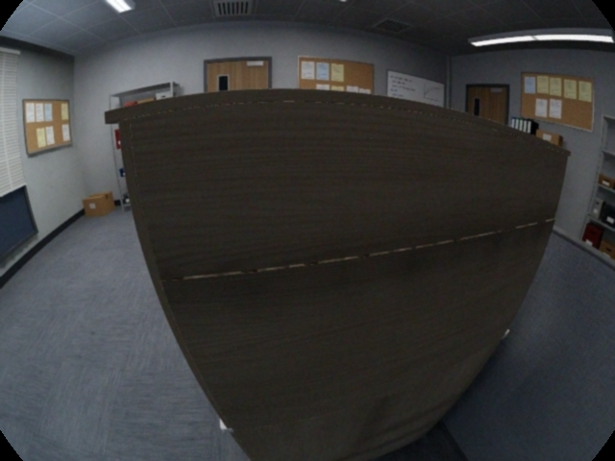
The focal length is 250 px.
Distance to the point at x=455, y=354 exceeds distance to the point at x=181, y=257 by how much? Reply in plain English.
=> Along the viewing axis, the point at x=455, y=354 lies beyond the point at x=181, y=257 by 19.7 cm.
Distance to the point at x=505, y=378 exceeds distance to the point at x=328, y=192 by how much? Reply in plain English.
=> Along the viewing axis, the point at x=505, y=378 lies beyond the point at x=328, y=192 by 31.2 cm.
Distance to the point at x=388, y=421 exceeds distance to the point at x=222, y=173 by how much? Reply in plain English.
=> Along the viewing axis, the point at x=388, y=421 lies beyond the point at x=222, y=173 by 27.9 cm.
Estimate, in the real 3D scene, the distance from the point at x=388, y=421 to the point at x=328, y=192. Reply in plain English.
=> A straight line from the point at x=388, y=421 to the point at x=328, y=192 would be 55.2 cm long.
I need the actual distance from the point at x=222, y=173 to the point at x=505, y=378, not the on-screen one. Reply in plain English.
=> Taking depth into account, the point at x=222, y=173 and the point at x=505, y=378 are 87.6 cm apart.
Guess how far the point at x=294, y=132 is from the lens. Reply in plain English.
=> The range from the camera to the point at x=294, y=132 is 16.0 cm.
